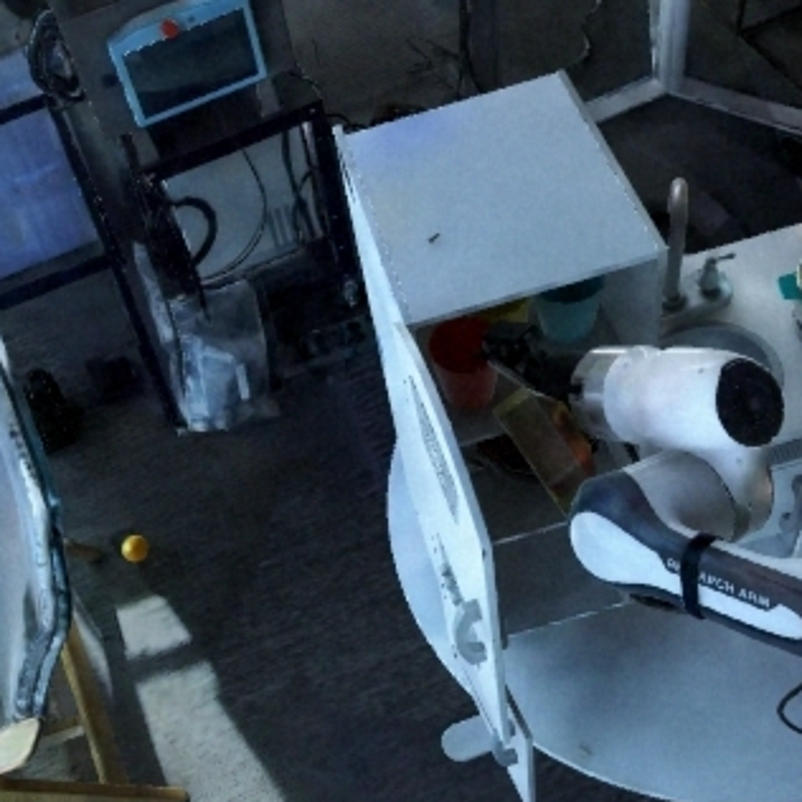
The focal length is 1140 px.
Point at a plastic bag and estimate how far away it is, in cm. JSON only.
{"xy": [244, 351], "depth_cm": 297.7}
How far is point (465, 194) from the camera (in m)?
1.152
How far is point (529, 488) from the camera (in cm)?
147.1
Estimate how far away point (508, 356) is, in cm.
114.1
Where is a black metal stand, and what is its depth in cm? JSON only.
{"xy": [199, 130], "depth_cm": 258.0}
